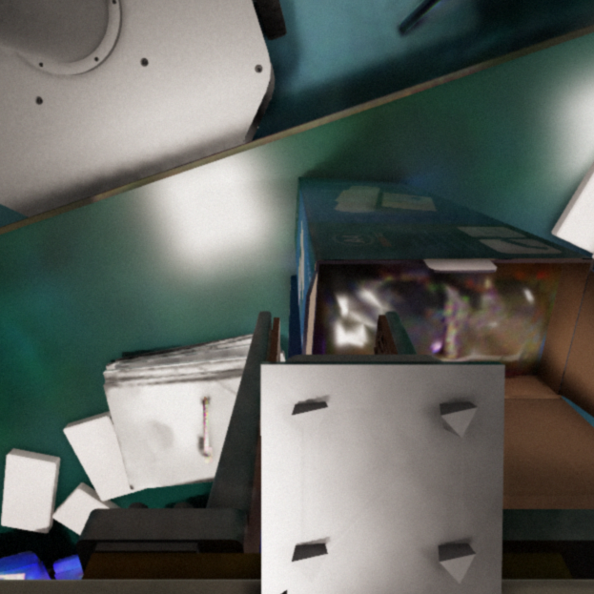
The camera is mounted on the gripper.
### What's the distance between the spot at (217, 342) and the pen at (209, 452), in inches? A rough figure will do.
5 inches

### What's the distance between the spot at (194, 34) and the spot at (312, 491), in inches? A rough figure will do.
34 inches

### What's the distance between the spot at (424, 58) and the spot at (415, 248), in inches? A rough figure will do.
42 inches

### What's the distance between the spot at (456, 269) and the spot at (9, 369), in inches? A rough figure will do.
24 inches

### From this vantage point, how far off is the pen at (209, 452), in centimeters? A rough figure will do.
60 centimeters

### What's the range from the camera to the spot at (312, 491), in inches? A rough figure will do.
2 inches

